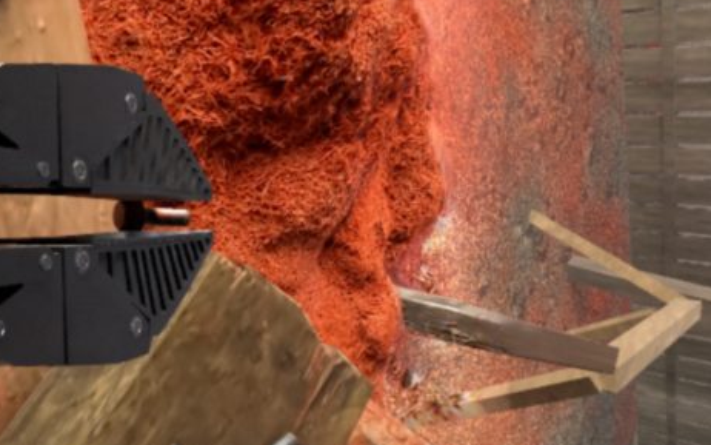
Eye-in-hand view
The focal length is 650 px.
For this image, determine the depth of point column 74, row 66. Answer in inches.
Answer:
5.5
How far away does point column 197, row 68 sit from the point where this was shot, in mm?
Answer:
909
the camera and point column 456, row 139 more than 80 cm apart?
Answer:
Yes.
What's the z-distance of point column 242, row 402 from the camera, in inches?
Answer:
14.8
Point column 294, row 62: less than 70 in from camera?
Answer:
Yes.
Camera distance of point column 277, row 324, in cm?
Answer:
38.9
